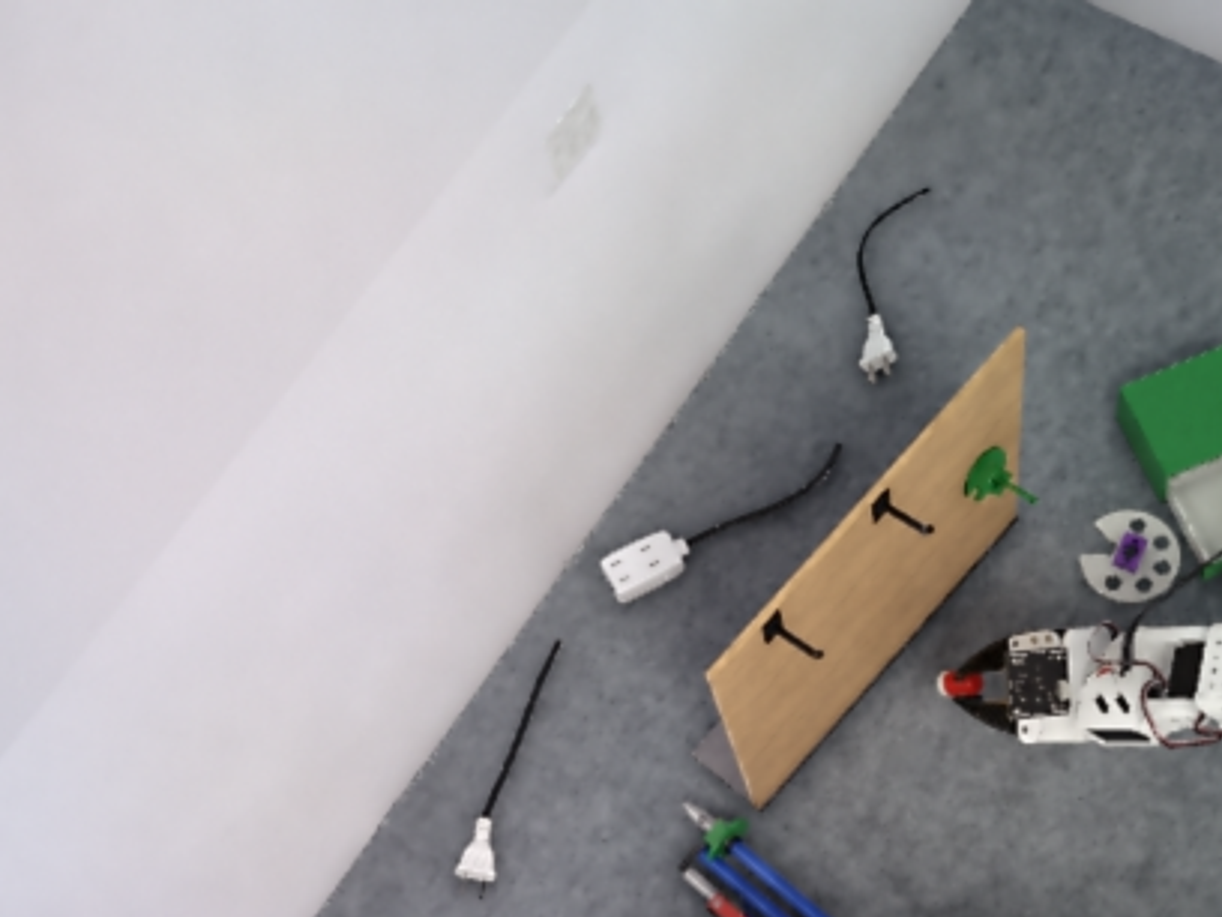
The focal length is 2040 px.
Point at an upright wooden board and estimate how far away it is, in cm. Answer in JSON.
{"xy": [765, 675], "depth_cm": 112.8}
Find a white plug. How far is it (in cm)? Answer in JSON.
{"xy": [480, 852], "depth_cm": 129.9}
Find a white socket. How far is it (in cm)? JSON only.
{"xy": [627, 582], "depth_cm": 134.6}
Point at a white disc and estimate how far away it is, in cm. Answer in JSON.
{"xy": [1118, 522], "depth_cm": 133.9}
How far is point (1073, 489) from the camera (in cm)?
135.5
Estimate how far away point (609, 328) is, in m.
1.246
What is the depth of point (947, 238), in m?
1.436
